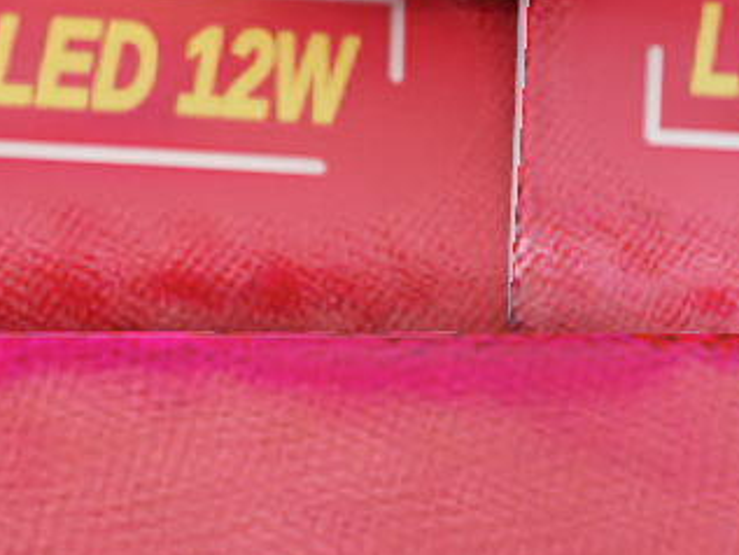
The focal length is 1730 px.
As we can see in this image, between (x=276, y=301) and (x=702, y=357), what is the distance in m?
0.036

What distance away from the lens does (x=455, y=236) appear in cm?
13.8

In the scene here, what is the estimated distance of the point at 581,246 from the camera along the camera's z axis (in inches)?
5.40

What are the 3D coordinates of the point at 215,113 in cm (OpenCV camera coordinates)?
(-1.2, -1.3, 13.9)

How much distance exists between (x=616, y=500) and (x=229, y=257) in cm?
4.1

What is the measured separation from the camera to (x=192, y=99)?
139 mm

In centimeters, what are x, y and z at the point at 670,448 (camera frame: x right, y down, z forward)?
(1.9, 1.1, 11.0)

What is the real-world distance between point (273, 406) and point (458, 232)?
1.26 inches

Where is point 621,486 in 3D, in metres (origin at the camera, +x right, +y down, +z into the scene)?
(0.016, 0.013, 0.109)

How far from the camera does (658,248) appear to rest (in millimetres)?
138

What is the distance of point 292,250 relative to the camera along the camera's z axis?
13.6cm

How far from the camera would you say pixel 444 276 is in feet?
0.448

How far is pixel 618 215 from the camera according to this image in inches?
5.43

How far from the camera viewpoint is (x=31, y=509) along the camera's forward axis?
108 mm

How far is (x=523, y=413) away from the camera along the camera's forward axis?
111mm

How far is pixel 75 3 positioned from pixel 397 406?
5.0cm

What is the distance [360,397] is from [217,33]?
0.138 ft
